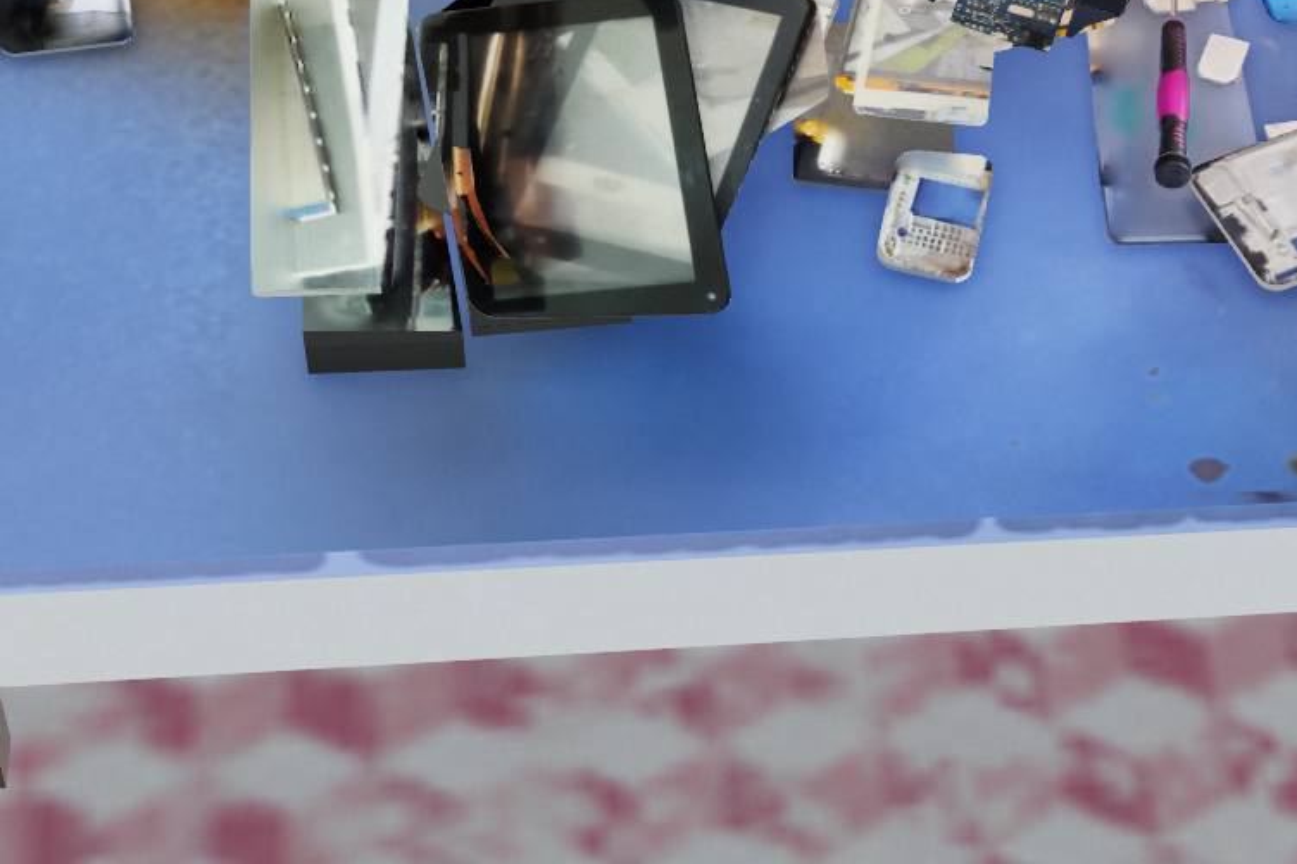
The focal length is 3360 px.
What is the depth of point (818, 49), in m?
1.54
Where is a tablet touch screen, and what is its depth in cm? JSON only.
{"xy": [578, 150], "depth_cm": 147.7}
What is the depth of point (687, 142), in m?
1.48
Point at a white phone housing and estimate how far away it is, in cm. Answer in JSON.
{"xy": [932, 209], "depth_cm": 149.8}
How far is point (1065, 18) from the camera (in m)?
1.56
